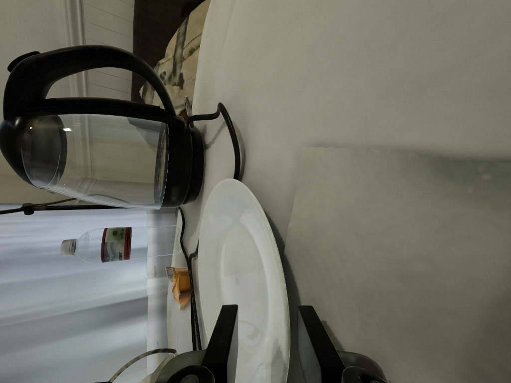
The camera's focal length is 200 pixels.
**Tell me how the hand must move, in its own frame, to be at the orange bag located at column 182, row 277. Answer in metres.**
left 0.127, down 0.059, forward 0.250

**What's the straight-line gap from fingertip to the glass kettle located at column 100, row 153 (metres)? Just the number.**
0.250

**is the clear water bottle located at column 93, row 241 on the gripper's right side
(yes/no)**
no

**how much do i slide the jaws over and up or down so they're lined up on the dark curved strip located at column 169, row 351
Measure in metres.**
left 0.125, down 0.146

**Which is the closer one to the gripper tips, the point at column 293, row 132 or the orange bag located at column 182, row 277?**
point at column 293, row 132

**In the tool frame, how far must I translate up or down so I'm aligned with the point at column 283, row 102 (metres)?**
up 0.125

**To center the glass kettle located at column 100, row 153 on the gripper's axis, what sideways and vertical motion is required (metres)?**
left 0.181, up 0.116

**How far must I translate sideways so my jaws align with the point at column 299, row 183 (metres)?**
right 0.019

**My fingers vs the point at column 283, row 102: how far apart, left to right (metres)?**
right 0.014

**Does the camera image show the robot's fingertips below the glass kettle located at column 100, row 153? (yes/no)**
yes

